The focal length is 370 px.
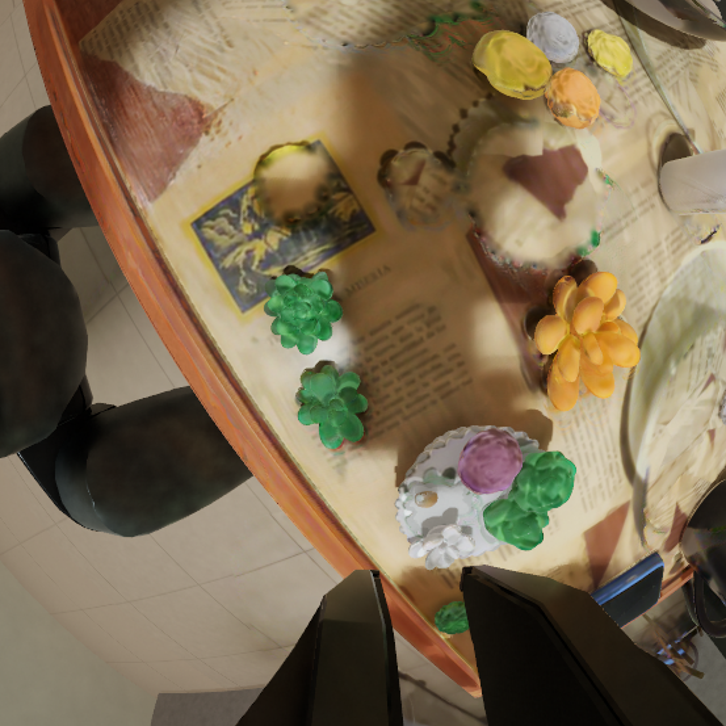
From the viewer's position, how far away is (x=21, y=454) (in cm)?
16.7

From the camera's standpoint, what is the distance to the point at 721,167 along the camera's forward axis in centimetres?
8.5

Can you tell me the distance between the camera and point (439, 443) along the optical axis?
136 millimetres

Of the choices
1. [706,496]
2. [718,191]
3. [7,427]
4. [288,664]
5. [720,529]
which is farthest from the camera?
[706,496]

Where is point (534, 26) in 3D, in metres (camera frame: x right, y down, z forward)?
(0.074, -0.139, 0.098)

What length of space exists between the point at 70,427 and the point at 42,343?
0.247ft

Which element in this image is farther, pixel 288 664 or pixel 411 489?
pixel 411 489

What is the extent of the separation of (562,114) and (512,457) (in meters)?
0.137

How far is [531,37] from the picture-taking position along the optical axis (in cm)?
10.3

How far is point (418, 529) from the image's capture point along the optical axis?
0.479 feet

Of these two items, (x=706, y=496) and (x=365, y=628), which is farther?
(x=706, y=496)

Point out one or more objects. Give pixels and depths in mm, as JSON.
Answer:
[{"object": "orange flower", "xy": [565, 104], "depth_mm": 108}, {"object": "purple flower", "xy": [495, 464], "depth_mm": 123}, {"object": "yellow flower", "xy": [517, 79], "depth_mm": 105}, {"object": "large orange succulent", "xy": [592, 360], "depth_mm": 121}, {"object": "black mug", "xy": [712, 548], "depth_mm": 152}, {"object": "green succulent", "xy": [296, 297], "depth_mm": 124}]

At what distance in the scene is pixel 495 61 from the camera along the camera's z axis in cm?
10.2

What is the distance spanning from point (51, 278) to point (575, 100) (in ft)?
0.951

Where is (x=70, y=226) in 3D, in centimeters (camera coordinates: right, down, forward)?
(-21.2, -9.7, 19.8)

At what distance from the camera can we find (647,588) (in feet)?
0.609

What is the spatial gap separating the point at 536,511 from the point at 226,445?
0.222 meters

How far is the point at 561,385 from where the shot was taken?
0.140 metres
